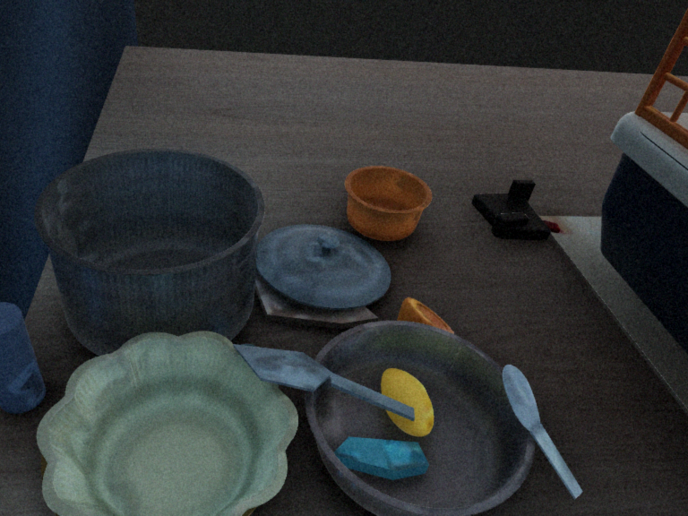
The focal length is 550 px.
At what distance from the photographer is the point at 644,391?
338 mm

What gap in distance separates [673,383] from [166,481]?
293mm

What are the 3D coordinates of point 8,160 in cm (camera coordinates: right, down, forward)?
(-20.6, -6.0, 32.0)

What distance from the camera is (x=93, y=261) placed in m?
0.343

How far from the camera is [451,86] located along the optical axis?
69.0cm

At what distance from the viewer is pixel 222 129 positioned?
0.522 metres

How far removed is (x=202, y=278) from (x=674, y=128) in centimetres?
30.3

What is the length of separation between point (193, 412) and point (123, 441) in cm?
3.5

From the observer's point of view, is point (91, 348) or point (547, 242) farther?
point (547, 242)

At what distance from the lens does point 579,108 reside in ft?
2.246

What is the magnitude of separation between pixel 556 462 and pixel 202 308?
18.1 centimetres

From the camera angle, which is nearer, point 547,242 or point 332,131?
point 547,242

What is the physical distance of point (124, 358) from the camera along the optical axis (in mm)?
253

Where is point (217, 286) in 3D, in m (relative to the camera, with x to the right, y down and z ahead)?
(-0.065, 0.014, 0.274)

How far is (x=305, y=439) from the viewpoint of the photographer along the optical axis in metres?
0.276

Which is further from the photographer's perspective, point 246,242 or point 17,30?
point 17,30

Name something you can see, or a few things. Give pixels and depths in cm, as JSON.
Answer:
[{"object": "orange round container", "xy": [379, 214], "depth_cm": 39.6}, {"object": "big pot", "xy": [133, 231], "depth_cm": 35.7}, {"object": "blue-grey pot lid", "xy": [314, 271], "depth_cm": 35.4}, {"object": "blue cylinder", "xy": [1, 348], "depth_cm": 23.2}]

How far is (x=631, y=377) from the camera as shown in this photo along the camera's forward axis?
345 mm
